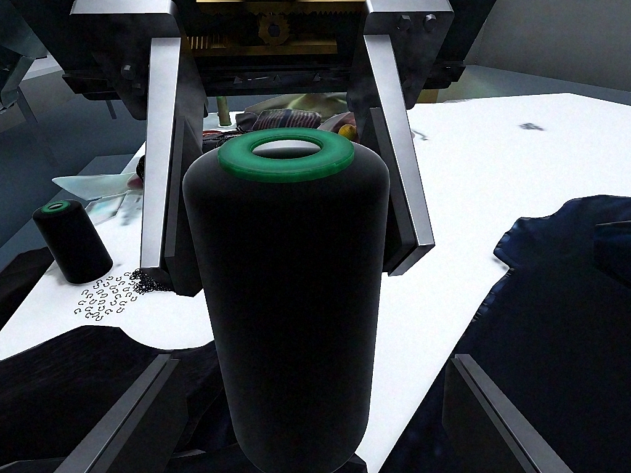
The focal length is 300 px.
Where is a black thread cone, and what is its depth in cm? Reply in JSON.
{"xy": [293, 389], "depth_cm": 7.7}
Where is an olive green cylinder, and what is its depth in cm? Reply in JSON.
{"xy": [222, 117], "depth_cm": 107.7}
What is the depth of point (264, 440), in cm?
9.3
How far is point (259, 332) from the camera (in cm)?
6.7
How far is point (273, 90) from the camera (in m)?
0.126
